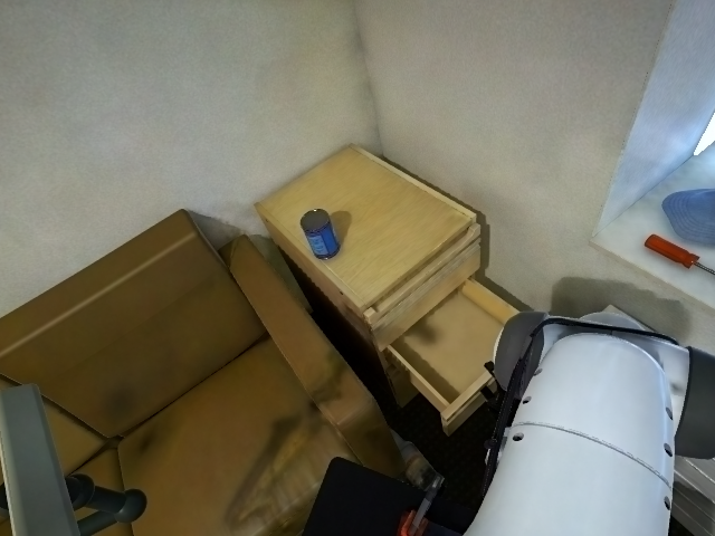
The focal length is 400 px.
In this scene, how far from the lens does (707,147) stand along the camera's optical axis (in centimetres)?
95.6

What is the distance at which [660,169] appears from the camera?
876 millimetres

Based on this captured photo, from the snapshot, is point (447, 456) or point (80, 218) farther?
point (447, 456)

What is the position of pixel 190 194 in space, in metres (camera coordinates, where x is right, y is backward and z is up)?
(-0.472, -1.115, 0.206)

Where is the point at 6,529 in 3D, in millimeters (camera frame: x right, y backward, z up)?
(-969, -1079, -722)

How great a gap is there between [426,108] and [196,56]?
0.594 m

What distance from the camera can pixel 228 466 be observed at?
103.6cm

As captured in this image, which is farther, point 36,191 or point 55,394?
point 55,394

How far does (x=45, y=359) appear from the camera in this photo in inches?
38.24

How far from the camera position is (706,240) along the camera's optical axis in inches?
31.17

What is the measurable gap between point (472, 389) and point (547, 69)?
2.295 ft

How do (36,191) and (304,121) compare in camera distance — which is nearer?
(36,191)

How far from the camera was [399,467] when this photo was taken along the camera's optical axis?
1.220 meters

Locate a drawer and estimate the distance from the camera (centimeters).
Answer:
(381,334), 102.3 centimeters

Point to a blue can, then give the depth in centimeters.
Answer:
(320,226), 97.4 centimeters

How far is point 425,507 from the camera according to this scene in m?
0.622

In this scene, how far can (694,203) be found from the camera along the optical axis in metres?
0.805

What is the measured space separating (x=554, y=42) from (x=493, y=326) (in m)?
0.752

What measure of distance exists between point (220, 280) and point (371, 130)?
70.9cm
